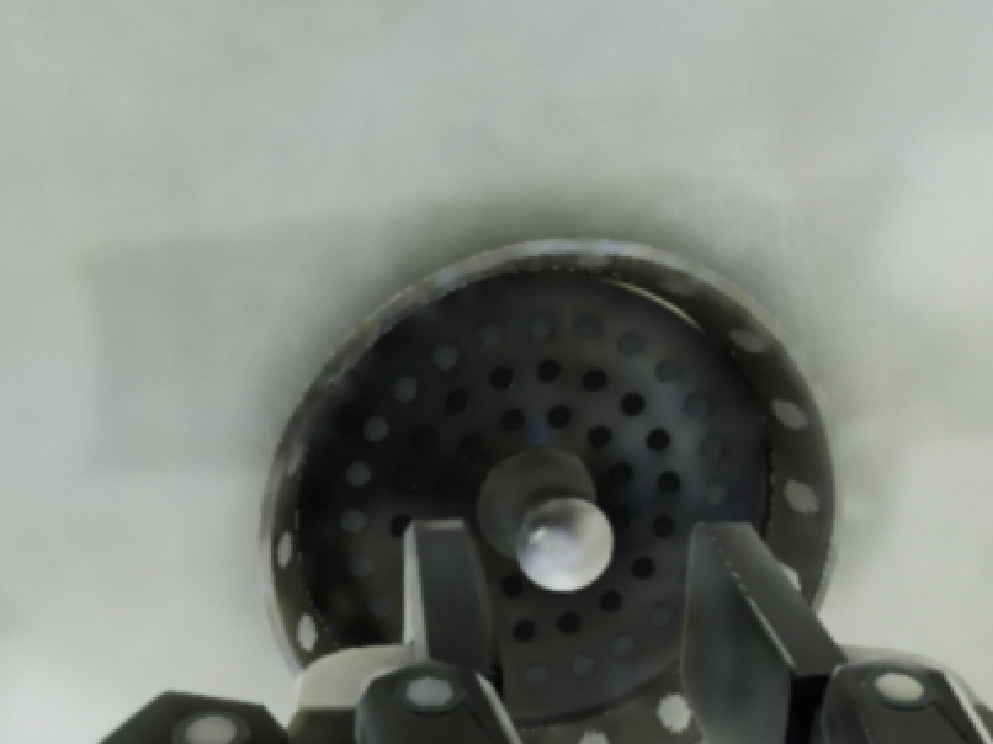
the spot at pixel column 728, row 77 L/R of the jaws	right
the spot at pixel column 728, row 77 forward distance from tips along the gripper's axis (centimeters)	5.4
